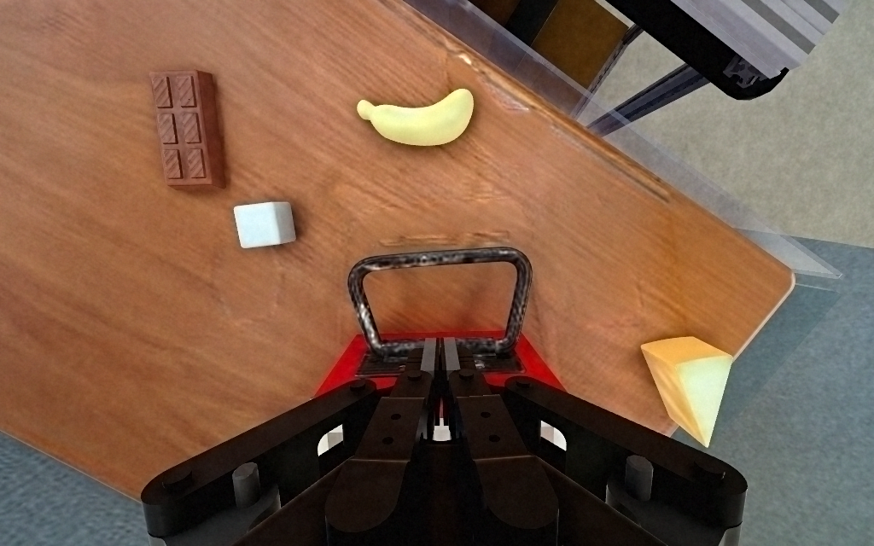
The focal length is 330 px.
Input: Am I to the right of the light blue cube, meaning I should slide left?
[A] No
[B] Yes
Output: [B] Yes
Input: Am I to the right of the brown chocolate bar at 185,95, meaning I should slide left?
[A] Yes
[B] No
Output: [A] Yes
Input: Am I to the right of the yellow cheese wedge, meaning I should slide left?
[A] No
[B] Yes
Output: [A] No
Input: Am I to the right of point 871,381, meaning I should slide left?
[A] Yes
[B] No
Output: [B] No
Input: Am I to the right of point 708,258, meaning I should slide left?
[A] No
[B] Yes
Output: [A] No
Input: Am I to the right of point 46,480, meaning I should slide left?
[A] No
[B] Yes
Output: [B] Yes
Input: The yellow banana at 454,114 is the target. How far do I shift sideways and vertically to align?
[A] 0 in right and 5 in up
[B] 0 in right and 5 in down
Output: [A] 0 in right and 5 in up
Input: How far should I advance the hand so its fingertips are level with the light blue cube? Answer in inches. Roughly is fine.
Output: 2 in
